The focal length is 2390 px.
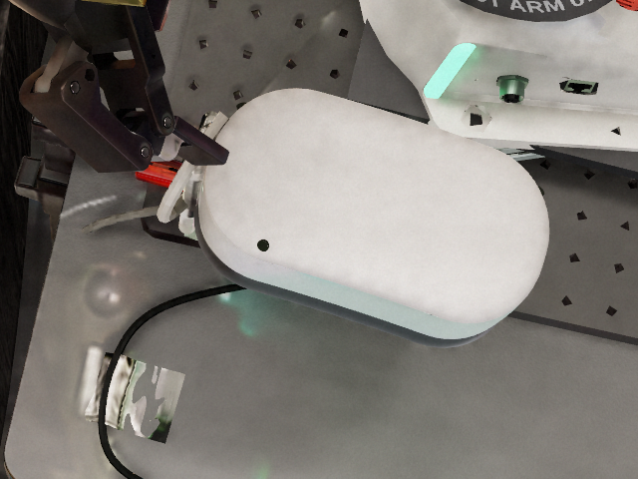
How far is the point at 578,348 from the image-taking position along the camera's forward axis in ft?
4.369

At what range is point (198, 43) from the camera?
1.349 m

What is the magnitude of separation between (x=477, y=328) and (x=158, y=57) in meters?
0.234

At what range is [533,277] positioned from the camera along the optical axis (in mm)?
1129

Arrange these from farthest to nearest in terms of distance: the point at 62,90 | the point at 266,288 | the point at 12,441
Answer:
the point at 12,441, the point at 266,288, the point at 62,90

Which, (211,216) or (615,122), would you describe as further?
(615,122)

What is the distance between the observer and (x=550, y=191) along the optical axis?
1344 millimetres

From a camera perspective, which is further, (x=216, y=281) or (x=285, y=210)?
(x=216, y=281)

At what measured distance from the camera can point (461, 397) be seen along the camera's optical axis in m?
1.317

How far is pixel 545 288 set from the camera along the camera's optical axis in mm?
1327

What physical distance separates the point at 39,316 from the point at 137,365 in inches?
2.36

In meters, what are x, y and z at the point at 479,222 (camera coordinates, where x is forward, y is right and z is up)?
(1.117, 0.075, 0.008)

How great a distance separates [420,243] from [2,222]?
0.430m

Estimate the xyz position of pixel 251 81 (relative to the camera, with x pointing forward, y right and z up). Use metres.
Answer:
(1.346, -0.038, 0.089)

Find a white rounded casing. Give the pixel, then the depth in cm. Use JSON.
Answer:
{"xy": [400, 211], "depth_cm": 111.0}

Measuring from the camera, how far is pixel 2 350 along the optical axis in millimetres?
1548

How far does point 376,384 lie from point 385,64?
6.95 inches

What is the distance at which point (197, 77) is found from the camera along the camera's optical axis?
134.3 cm
